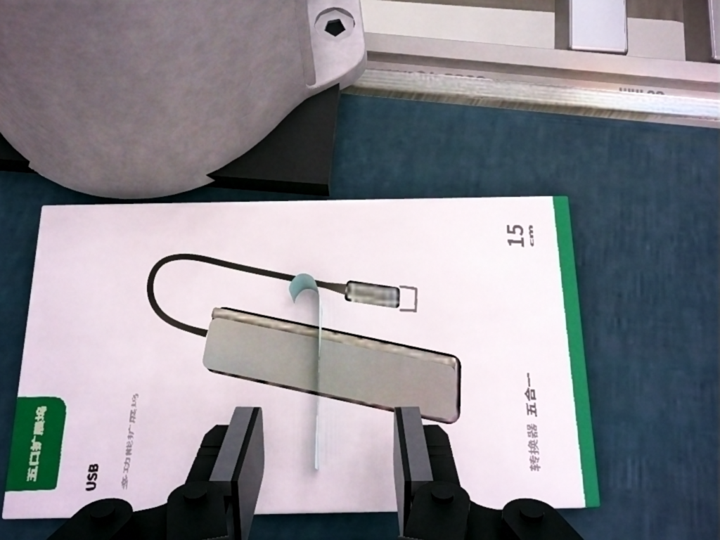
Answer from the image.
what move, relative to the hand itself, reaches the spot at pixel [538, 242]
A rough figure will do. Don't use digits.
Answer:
Three inches to the right, one inch up and three inches forward.
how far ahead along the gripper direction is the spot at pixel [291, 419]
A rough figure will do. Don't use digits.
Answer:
Two inches.
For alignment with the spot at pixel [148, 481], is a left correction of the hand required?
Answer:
Yes.
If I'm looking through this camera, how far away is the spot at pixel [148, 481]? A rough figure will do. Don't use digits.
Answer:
Nine inches.
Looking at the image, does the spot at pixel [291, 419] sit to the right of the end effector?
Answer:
No.
